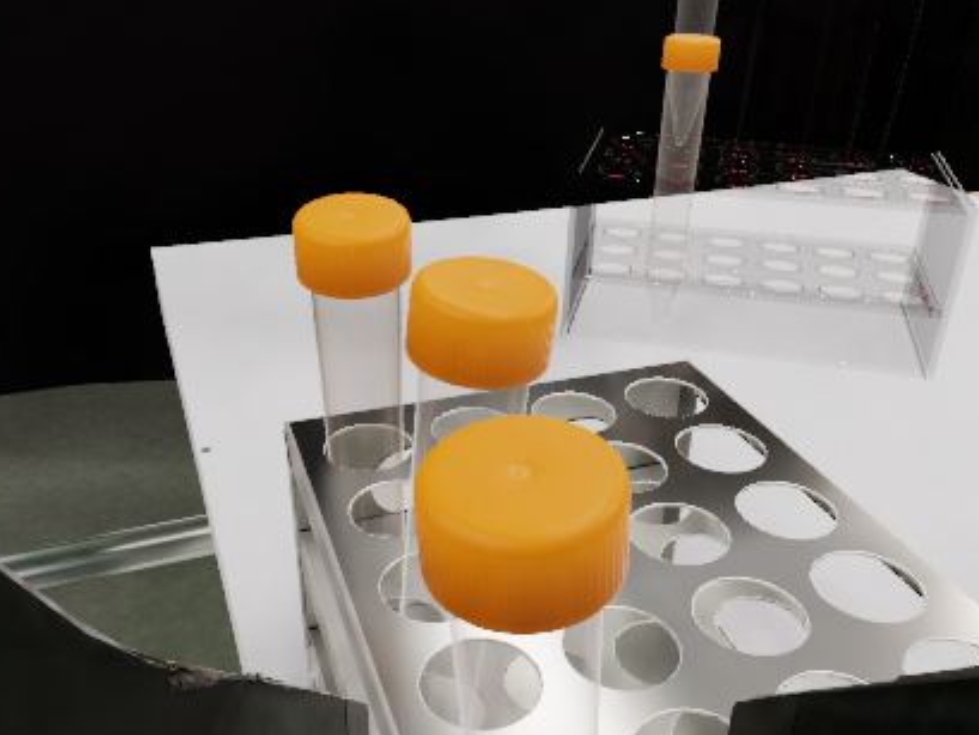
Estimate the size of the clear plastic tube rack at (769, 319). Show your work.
True span ≈ 15.8 cm
Edges: (567, 222), (962, 271)
Span in the image = √((962 − 567)² + (271 − 222)²) = 398 px
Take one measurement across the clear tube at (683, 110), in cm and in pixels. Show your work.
True span ≈ 4.1 cm
Edges: (676, 179), (688, 72)
Span in the image = √((688 − 676)² + (179 − 72)²) = 108 px
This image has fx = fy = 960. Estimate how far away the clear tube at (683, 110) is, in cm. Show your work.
Depth = focal length × true span / span in the image = 960 × 4.1 / 108 = 36.4 cm
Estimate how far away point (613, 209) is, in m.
0.576
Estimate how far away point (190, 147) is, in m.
1.247
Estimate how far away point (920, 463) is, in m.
0.338
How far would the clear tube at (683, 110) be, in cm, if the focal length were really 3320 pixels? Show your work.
Depth = focal length × true span / span in the image = 3320 × 4.1 / 108 = 126.0 cm
